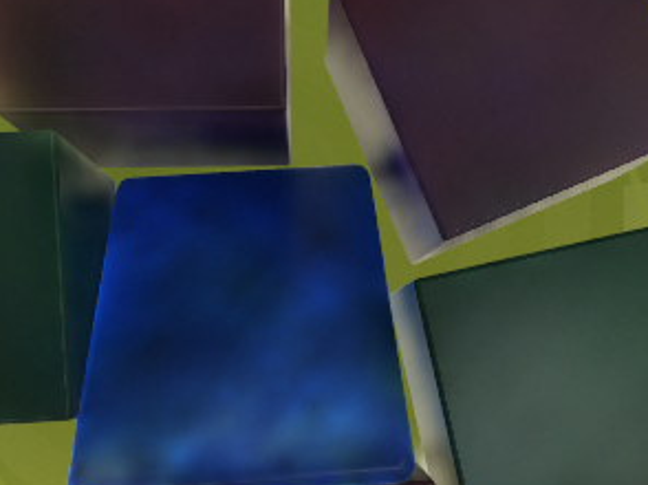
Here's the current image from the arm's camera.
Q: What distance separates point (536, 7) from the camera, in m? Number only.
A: 0.083
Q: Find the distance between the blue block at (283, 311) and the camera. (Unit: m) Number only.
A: 0.086
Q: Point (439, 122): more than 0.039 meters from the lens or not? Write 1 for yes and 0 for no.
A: 1
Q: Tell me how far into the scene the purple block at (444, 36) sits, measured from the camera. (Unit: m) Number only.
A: 0.082
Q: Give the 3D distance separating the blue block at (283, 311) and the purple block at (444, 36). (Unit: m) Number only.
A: 0.028
